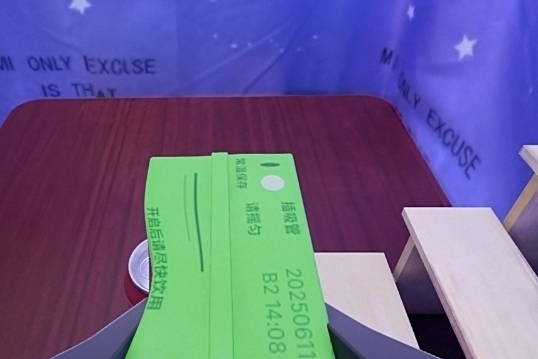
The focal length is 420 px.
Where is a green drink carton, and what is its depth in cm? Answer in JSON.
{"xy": [219, 339], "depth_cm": 7.4}
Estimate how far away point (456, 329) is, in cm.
26.6
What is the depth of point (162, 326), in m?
0.077
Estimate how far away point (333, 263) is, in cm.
37.1
